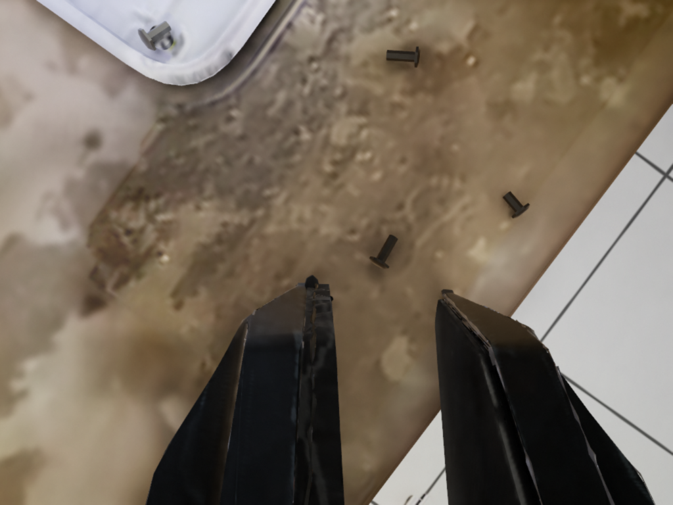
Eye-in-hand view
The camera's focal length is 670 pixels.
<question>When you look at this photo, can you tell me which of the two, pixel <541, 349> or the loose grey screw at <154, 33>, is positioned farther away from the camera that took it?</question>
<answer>The loose grey screw at <154, 33>.</answer>
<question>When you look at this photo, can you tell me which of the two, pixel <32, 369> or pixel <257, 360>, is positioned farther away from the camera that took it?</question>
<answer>Pixel <32, 369>.</answer>
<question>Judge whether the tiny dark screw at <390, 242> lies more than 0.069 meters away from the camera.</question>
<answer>Yes.</answer>
